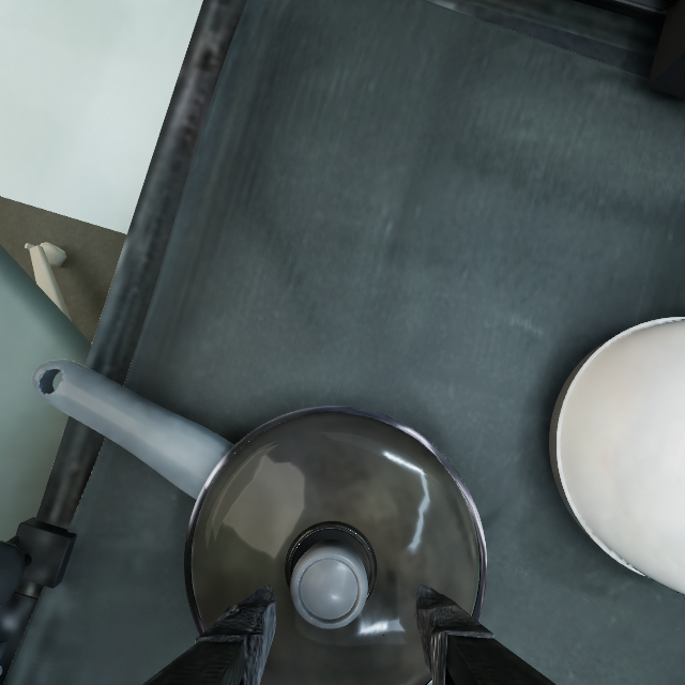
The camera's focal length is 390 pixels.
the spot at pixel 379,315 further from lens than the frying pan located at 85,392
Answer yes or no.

yes

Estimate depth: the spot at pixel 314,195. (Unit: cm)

20.2 centimeters

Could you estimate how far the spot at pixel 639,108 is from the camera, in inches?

8.2 inches

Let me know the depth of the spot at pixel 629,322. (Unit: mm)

200 millimeters

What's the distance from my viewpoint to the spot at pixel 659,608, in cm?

19.2 centimeters

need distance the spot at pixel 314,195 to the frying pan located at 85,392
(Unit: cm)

14.0 centimeters

